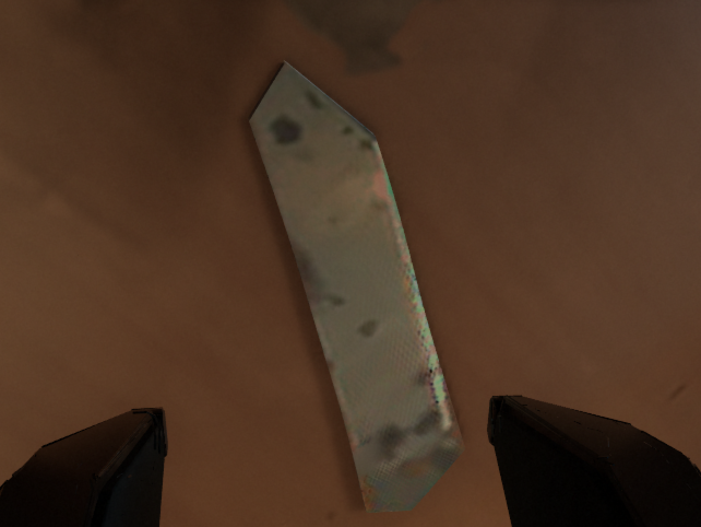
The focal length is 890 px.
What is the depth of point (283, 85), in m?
0.121
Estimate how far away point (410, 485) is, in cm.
16.9
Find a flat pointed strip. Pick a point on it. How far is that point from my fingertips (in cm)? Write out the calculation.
Where the fingertips would meet: pixel (328, 419), depth ≈ 10.1 cm
Flat pointed strip: pixel (371, 295), depth ≈ 14.3 cm
Forward = object depth - fingertip depth = 14.3 - 10.1 = 4.2 cm
Right of the fingertips ≈ 0.6 cm
Down from the fingertips ≈ -1.5 cm
Straight-line distance = √(forward² + right² + down²) = √(4.2² + 0.6² + (-1.5)²) = 4.5 cm
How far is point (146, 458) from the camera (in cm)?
8.6
